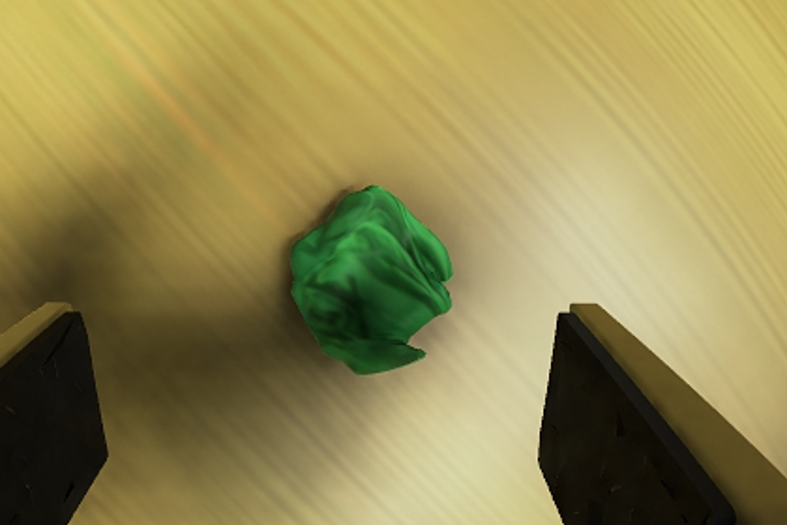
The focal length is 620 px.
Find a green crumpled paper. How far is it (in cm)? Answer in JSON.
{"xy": [373, 263], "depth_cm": 14.2}
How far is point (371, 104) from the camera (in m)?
0.16
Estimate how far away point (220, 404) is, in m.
0.16
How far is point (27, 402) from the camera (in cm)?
6.2
